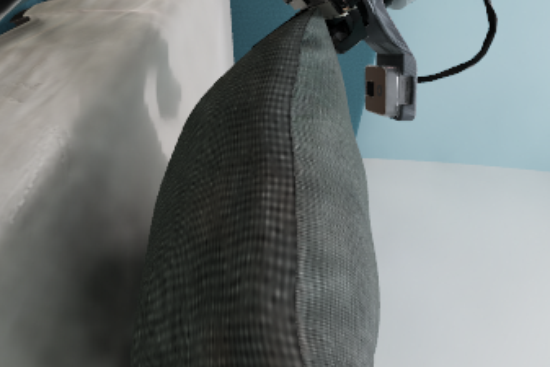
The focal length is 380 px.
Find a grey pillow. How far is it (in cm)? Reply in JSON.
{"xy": [283, 346], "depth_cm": 10.2}
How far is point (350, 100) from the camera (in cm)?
136.2
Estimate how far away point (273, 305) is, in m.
0.113
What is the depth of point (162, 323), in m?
0.137
